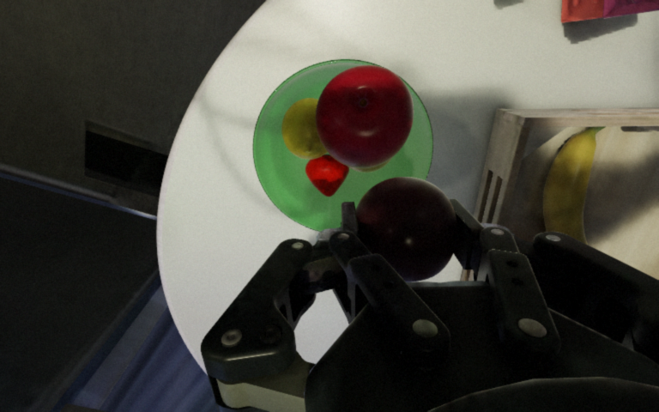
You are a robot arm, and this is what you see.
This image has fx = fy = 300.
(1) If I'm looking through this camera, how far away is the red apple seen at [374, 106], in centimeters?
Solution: 20.9 centimeters
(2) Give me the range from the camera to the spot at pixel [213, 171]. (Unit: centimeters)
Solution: 35.3 centimeters
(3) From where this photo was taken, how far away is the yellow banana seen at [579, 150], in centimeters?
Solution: 30.9 centimeters
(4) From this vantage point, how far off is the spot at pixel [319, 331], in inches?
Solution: 18.2 inches
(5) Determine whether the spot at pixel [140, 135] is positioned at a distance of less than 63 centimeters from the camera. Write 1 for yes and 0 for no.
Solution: 0
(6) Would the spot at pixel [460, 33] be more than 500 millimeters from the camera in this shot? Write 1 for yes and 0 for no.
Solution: 0
